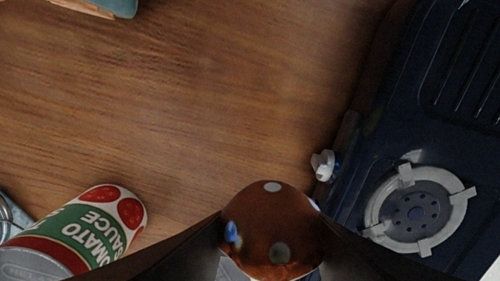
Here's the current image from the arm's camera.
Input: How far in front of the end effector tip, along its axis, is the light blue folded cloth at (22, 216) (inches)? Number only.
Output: 2.5
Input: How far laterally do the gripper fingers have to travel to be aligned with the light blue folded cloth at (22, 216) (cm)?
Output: 24.5 to the left
